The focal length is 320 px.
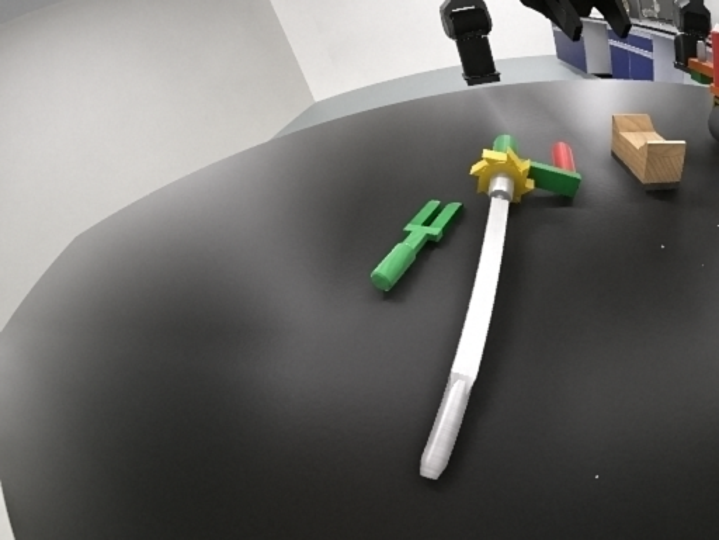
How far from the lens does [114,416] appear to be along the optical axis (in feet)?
0.56

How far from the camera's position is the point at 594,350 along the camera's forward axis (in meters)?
0.10

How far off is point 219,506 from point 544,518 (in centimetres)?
13.3

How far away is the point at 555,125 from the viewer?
0.25 m

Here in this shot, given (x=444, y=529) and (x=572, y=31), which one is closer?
(x=444, y=529)

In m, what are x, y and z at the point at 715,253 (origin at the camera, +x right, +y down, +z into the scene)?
(0.202, -0.009, 0.097)

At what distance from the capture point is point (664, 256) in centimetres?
11.5

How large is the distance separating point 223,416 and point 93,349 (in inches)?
9.62

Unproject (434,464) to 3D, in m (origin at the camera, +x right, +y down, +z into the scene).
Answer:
(0.026, 0.066, 0.092)

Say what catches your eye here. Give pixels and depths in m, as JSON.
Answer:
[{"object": "green two-pronged fork", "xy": [409, 246], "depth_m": 0.175}, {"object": "cradle", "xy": [657, 169], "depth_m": 0.137}, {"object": "crank shaft", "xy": [509, 182], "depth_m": 0.166}]

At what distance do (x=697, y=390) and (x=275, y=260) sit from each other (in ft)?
0.88

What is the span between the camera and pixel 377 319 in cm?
16.1

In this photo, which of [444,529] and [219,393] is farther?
[219,393]

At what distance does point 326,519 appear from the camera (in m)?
0.09

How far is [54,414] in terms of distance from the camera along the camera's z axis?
196 millimetres

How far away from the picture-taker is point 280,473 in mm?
114

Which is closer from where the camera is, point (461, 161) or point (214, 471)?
point (214, 471)

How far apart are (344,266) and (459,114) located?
0.27 m
